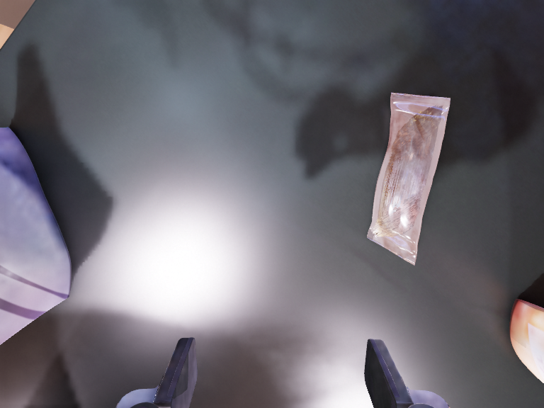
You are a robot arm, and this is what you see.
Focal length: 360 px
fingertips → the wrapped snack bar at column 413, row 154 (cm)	17.9
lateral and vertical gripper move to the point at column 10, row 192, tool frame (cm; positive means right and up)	[-20.2, 4.3]
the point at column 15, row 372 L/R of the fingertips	left
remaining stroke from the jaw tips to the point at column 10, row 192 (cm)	12.2
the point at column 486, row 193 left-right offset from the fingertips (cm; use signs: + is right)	17.1
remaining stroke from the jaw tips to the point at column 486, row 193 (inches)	5.6
